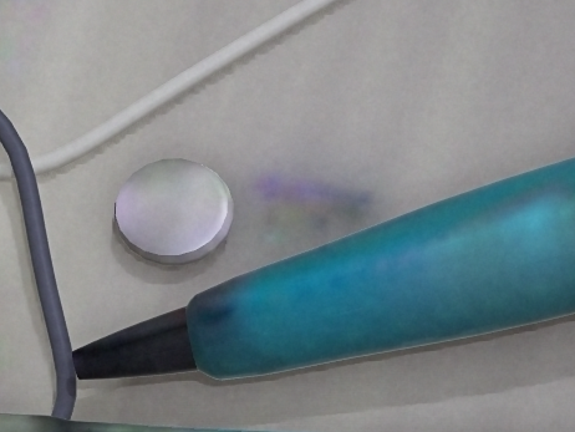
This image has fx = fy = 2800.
what is distance of the small silvery disc at (x=201, y=206) to the camera
In millimeters, please.
Roughly 453 mm
How far is the teal soldering iron at (x=492, y=283) from me, looking through this camera? In millimeters, please.
Roughly 422 mm
camera to the spot at pixel (x=532, y=178) distance pls
In millimeters, please.
Roughly 426 mm
How far away does the spot at pixel (x=217, y=319) sit from the point where this was shot? In millimeters, please.
Roughly 431 mm
Can you tell how far the spot at pixel (x=505, y=248) is from the camera? In millimeters, please.
Roughly 421 mm
